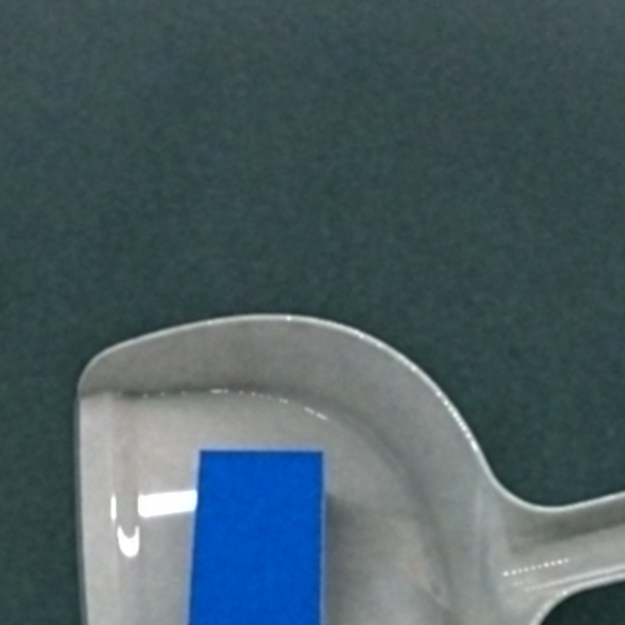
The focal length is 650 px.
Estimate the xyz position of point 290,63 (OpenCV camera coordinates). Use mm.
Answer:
(-15, -166, 414)

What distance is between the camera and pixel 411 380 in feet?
0.746

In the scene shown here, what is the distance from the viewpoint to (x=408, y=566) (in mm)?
244

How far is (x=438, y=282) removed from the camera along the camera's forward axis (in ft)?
1.043

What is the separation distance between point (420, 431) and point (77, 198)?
9.35 inches

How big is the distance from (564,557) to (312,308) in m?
0.164

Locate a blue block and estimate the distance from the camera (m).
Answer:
(266, 563), 0.202 m

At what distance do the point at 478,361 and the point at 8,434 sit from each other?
0.731 ft

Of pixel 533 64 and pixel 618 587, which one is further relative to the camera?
pixel 533 64

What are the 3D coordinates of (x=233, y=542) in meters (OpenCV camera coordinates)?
(-0.027, 0.076, 0.206)

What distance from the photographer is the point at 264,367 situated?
0.274 m

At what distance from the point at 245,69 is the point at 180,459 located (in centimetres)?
26.5

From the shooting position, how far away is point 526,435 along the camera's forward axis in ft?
0.901

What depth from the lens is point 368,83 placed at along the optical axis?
400mm

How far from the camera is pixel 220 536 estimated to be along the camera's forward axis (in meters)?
0.207

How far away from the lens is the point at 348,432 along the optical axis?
0.903 ft
